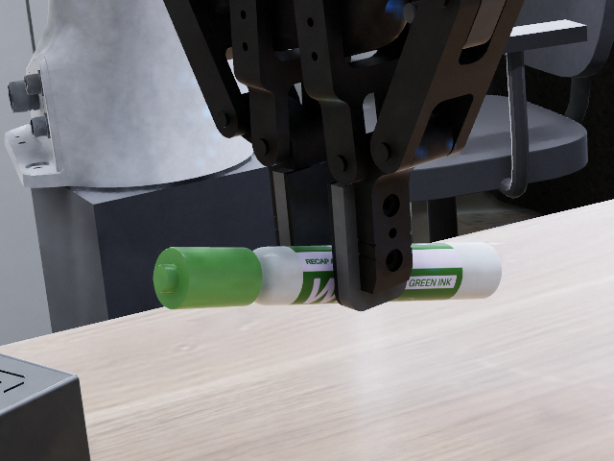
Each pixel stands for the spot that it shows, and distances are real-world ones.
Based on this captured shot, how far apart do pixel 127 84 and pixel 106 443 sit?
404mm

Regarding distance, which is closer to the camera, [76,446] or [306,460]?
[76,446]

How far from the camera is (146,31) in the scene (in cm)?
93.1

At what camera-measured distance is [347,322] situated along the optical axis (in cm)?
68.3

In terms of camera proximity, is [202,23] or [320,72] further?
[202,23]

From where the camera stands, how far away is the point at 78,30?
0.939m

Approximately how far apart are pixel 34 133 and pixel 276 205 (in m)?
0.605

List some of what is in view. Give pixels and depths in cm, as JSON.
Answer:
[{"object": "green marker cap", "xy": [202, 273], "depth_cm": 37.3}]

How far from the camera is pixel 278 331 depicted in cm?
67.9

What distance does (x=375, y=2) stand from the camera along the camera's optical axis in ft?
1.196

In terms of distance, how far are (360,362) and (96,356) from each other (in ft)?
0.415

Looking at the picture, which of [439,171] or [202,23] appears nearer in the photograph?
[202,23]

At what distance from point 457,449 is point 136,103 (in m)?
0.459

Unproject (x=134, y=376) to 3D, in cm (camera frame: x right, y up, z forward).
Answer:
(-7.7, -6.6, 64.2)

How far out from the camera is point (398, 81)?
1.179ft

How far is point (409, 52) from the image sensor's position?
1.161 ft

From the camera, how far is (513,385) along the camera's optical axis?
23.57 inches

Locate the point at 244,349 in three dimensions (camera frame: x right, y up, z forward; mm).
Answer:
(-29, -55, 662)
